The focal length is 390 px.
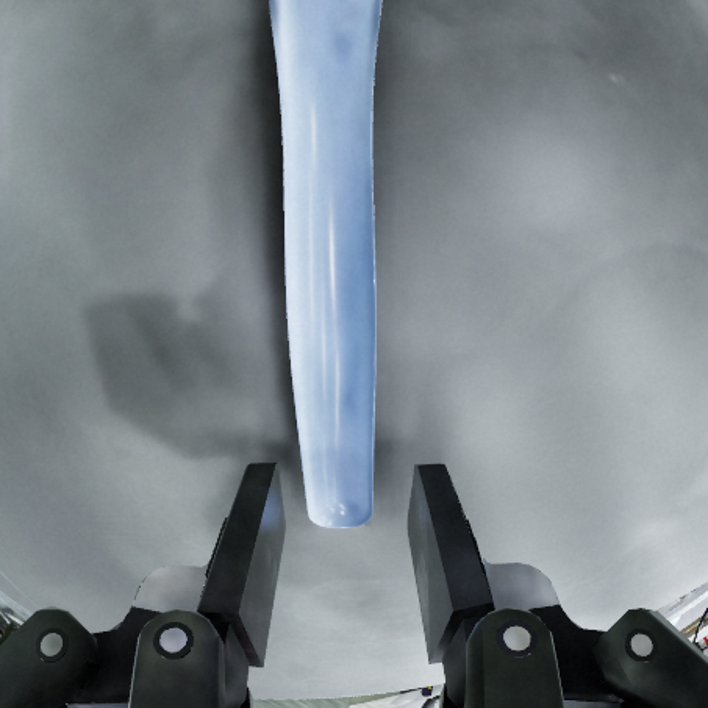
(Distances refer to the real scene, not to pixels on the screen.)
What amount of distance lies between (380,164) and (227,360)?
4.9 cm

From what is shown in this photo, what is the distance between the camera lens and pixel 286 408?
8.4cm

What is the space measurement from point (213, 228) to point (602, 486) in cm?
12.6

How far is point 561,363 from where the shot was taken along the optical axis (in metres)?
0.082

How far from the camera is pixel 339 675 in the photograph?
150 mm

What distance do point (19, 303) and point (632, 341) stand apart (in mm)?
151

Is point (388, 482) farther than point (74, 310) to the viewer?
Yes

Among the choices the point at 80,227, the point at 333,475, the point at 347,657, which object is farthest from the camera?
the point at 347,657

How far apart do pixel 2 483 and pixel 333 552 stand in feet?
0.402

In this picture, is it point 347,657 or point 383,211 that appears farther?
point 347,657

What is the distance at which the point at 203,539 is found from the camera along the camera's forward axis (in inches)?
4.03

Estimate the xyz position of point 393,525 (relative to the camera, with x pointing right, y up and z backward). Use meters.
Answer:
(0.011, -0.047, -0.101)

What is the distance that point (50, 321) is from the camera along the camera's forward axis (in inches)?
2.88

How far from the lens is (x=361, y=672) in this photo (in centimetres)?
14.8

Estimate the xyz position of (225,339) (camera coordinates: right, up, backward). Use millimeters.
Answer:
(-26, 3, -77)

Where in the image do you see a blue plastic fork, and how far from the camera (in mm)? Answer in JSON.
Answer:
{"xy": [333, 19], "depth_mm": 49}

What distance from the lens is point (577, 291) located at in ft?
0.246

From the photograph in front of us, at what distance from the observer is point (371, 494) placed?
0.088 m
